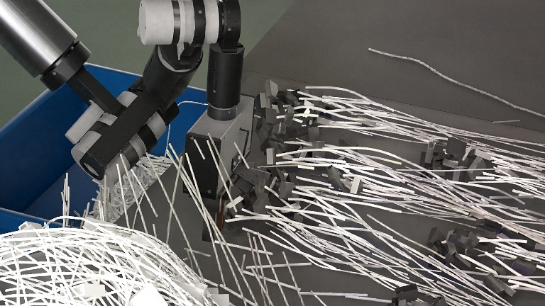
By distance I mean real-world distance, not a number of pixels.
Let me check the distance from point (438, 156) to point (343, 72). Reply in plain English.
The distance of point (438, 156) from point (343, 72) is about 0.40 m.
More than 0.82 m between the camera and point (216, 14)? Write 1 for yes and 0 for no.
1
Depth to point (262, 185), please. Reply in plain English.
The distance between the lens and point (262, 185) is 2.26 m.
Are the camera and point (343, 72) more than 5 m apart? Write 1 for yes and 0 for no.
0
